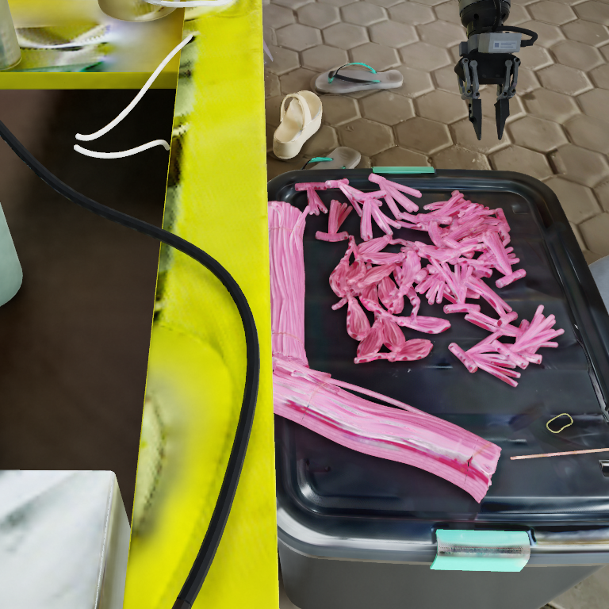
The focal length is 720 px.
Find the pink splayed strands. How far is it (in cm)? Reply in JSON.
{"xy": [313, 197], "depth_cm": 121.0}
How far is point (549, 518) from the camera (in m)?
0.86
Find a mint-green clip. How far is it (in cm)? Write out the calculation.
Location: (499, 544)
Edge pixels: (436, 549), (530, 551)
Span in pixels = sqrt((530 - 436)**2 + (551 - 549)**2) = 94 px
Physical span ~ 10.5 cm
Depth = focal length * physical span / span in pixels = 720 * 10.5 / 94 = 80.4 cm
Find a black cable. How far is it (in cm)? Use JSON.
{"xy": [192, 579], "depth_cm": 33.6}
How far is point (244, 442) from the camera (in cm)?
39.0
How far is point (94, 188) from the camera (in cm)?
78.9
